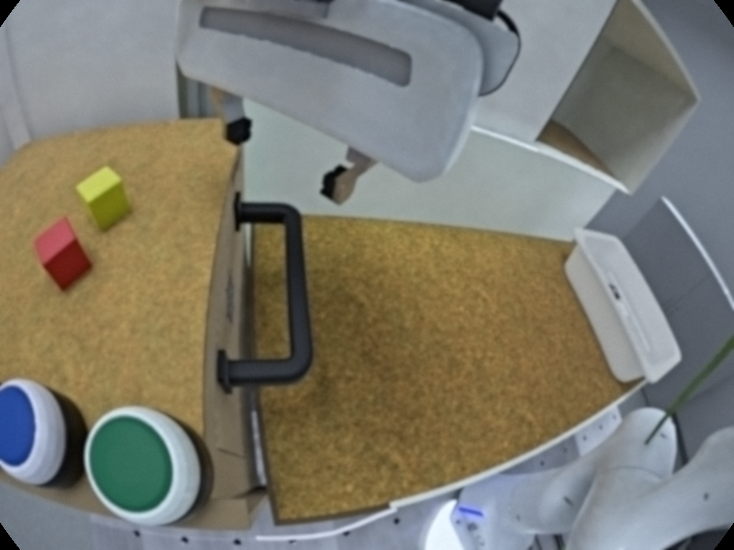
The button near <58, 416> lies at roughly 8.9 cm from the camera.
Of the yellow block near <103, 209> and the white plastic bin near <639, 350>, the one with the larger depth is the white plastic bin.
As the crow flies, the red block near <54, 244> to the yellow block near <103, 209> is 5.8 cm.
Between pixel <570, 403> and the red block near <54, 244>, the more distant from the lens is pixel <570, 403>.
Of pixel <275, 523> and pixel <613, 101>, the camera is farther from pixel <613, 101>.
